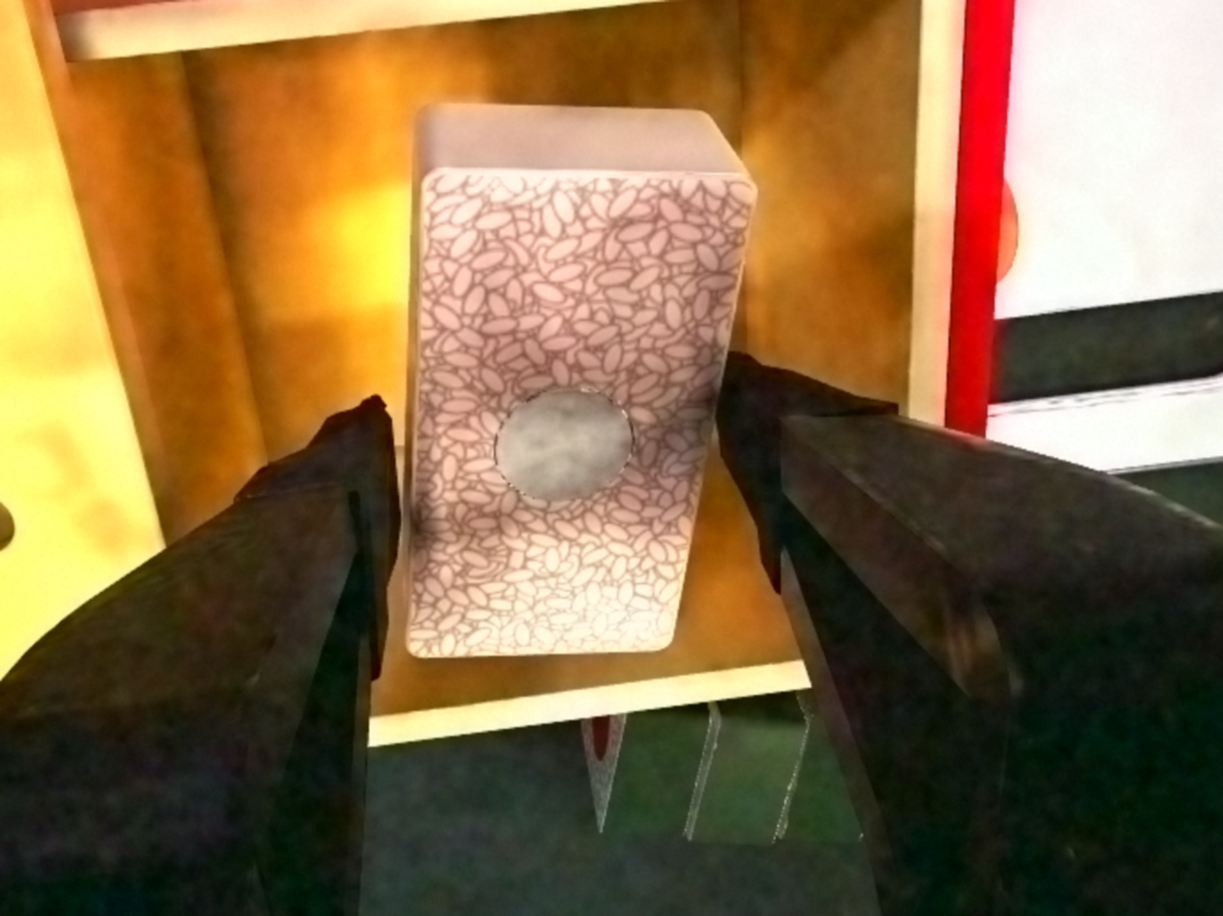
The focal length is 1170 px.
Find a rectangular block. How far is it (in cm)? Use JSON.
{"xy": [558, 544], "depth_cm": 14.9}
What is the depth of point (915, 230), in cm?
15.5
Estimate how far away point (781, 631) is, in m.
0.188
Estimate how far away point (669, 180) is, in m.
0.124
